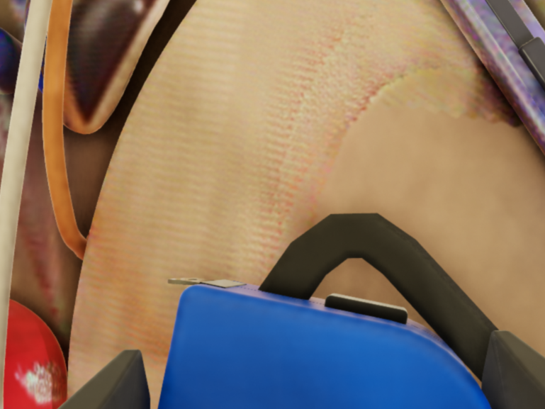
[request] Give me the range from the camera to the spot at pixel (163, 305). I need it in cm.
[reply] The spot at pixel (163, 305) sits about 17.3 cm away.
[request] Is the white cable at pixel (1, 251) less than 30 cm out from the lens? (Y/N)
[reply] Y
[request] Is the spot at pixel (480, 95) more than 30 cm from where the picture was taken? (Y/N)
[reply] N
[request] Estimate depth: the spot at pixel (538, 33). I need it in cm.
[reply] It's 16.2 cm away.
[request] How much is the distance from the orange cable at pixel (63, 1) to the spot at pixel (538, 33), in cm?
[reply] About 11.6 cm.
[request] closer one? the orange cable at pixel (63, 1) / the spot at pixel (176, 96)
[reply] Should be the orange cable at pixel (63, 1).
